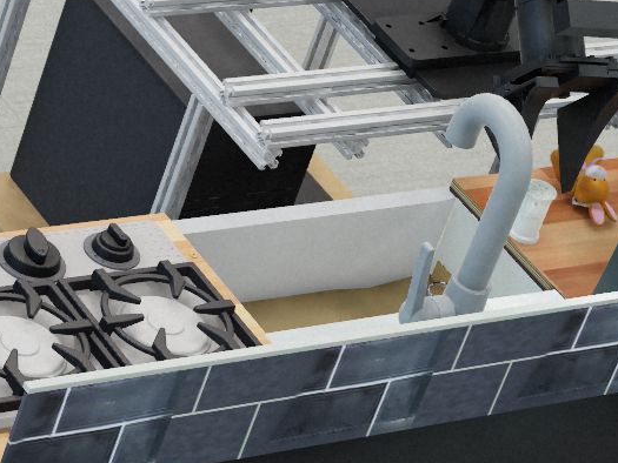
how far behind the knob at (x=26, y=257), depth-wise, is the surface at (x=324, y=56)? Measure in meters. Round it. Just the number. 1.0
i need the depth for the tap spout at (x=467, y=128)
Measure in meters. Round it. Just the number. 2.9
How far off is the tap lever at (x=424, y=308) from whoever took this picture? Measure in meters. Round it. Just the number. 2.9
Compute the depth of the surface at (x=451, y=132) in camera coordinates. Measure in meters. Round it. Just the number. 2.9
